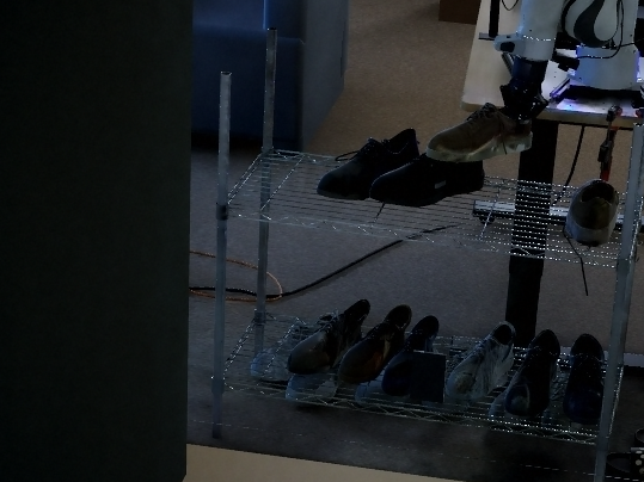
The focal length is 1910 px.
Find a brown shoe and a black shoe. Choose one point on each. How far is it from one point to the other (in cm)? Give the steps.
Brown shoe: pixel (478, 137), depth ≈ 419.6 cm
Black shoe: pixel (379, 155), depth ≈ 434.8 cm
Offset across the image ≈ 22.7 cm
Depth offset = 434.8 − 419.6 = 15.2 cm
Straight-line distance = √(offset across the image² + depth offset²) = √(22.7² + 15.2²) = 27.3 cm
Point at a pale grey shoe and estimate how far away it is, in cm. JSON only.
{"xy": [477, 368], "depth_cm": 439.6}
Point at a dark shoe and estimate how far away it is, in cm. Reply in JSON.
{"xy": [584, 390], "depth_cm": 432.8}
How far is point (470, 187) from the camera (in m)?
4.390
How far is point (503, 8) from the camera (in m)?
5.261
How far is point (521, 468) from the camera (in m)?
4.414
